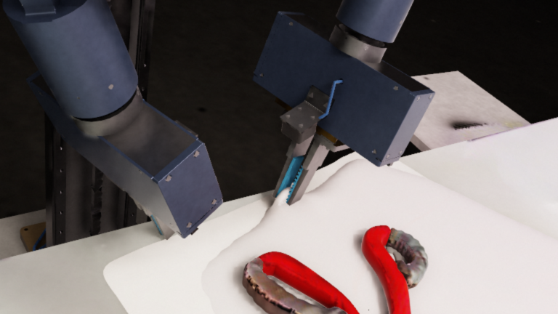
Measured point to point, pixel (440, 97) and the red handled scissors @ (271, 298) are 1442 mm apart.
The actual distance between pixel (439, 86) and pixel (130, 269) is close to 1522 mm.
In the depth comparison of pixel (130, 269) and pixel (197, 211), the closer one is pixel (197, 211).
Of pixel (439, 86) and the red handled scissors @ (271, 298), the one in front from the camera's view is the red handled scissors @ (271, 298).
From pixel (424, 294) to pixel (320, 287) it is 106 mm.
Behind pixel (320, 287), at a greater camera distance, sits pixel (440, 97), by 1309 mm.
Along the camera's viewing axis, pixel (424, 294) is 567 mm out.
